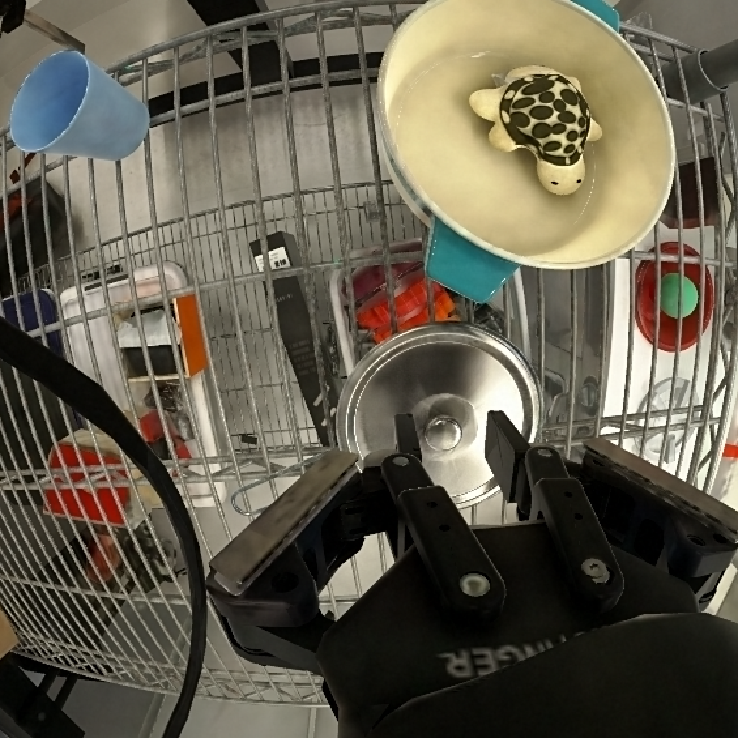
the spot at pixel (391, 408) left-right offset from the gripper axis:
Left: 0.9 in.
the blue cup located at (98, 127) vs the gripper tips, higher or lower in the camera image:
Higher.
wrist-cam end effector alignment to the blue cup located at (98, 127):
Left: 6.0 in, up: 5.6 in.
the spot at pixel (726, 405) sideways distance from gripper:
Right: 8.7 in.
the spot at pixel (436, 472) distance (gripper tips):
1.4 in.
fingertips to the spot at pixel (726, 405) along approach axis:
1.9 in.
